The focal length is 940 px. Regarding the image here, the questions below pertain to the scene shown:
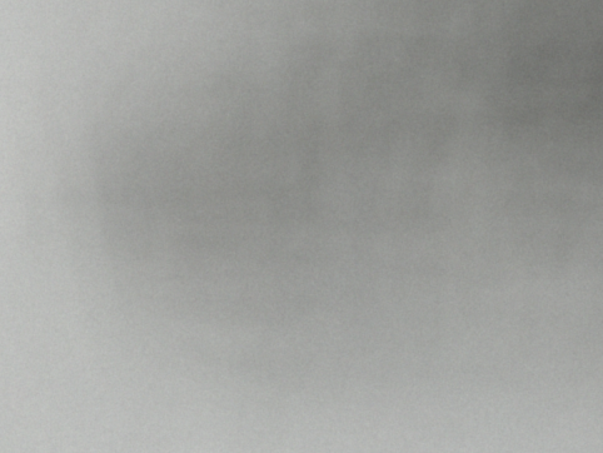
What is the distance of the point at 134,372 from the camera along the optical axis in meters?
0.156

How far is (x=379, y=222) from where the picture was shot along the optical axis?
14.4cm

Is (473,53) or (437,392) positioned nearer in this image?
(473,53)

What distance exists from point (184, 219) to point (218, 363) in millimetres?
27

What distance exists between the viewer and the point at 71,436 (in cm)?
16.1

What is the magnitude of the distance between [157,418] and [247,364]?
0.063 ft

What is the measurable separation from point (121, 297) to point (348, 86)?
4.9 centimetres

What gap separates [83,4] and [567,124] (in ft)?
0.233

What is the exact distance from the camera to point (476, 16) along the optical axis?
13.1cm

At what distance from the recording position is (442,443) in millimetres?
164

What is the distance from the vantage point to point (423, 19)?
131 mm

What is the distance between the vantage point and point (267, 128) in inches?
5.40

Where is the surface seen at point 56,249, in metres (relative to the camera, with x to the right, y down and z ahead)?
(-0.038, 0.004, 0.145)

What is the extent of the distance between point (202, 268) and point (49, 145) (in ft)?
0.098

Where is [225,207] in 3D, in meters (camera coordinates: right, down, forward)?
(-0.011, -0.003, 0.143)

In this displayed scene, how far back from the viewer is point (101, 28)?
0.427 feet

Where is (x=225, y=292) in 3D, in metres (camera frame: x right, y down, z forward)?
(-0.012, 0.010, 0.149)

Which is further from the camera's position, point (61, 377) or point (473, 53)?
point (61, 377)

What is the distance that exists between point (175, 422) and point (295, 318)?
2.9 centimetres

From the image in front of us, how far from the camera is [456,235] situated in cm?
14.6

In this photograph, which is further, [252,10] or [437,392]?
[437,392]
